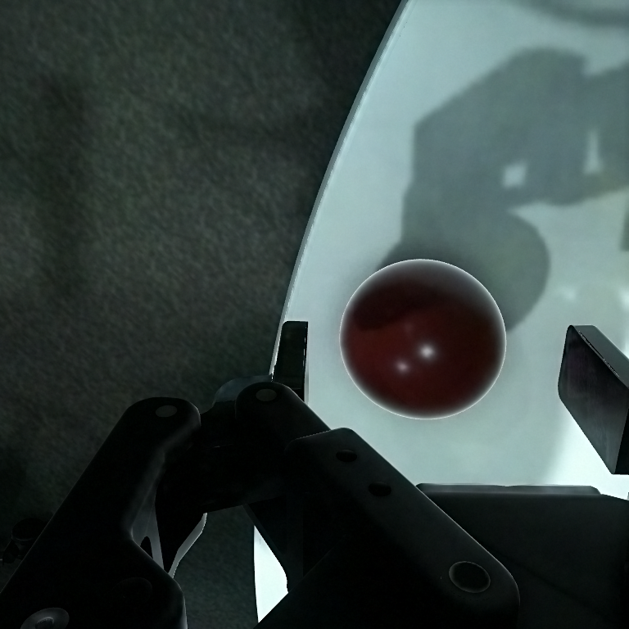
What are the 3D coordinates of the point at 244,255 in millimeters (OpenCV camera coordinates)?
(-112, -95, 993)

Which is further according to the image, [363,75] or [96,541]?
[363,75]

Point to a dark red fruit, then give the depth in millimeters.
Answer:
(441, 356), 178 millimeters

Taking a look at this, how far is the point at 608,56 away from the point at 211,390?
954 millimetres

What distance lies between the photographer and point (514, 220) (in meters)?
0.216

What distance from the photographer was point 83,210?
0.969m

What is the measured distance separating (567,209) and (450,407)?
84mm

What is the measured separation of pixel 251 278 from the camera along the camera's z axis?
1.008 meters

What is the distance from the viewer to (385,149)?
0.208 meters

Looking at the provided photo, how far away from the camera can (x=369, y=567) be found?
8.4 cm

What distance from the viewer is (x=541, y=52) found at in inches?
7.74

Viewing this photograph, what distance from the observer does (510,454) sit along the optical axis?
0.824 feet

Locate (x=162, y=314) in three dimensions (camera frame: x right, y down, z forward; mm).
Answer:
(-252, -1, 1033)

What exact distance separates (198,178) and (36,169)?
24.7cm

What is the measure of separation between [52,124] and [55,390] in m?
0.451

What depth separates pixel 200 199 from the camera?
37.82 inches

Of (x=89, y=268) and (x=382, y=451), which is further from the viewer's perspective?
(x=89, y=268)

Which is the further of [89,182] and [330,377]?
[89,182]
